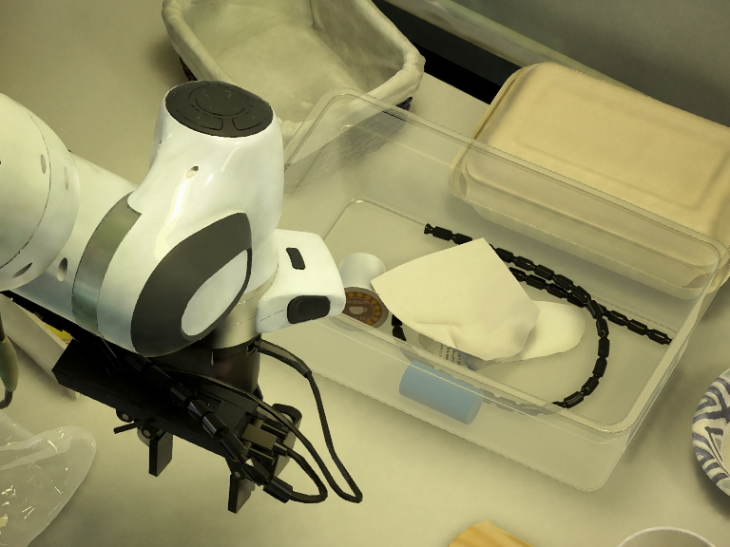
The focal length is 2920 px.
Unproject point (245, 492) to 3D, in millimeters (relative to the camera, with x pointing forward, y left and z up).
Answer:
(2054, 84, -154)

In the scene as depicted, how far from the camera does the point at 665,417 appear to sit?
2.242 m

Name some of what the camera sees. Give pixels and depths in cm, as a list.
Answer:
- paper towel [483, 317]: 228.4 cm

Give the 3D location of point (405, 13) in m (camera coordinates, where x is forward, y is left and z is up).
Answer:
(2.698, -0.037, 0.241)

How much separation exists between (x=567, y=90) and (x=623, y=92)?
4.4cm

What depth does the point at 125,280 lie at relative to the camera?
1778 millimetres

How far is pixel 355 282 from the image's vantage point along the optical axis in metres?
2.265

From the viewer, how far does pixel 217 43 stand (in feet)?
8.041

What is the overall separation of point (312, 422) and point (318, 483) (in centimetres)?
38.7

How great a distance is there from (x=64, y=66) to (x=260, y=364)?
0.355m

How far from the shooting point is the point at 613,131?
7.598ft

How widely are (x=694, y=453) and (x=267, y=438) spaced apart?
1.538ft

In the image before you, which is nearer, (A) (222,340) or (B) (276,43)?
(A) (222,340)

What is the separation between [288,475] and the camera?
2.215m

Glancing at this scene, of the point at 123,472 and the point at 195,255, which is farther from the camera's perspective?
the point at 123,472

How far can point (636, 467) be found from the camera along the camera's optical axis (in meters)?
2.215

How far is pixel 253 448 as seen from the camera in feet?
6.149

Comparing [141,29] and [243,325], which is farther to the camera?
[141,29]
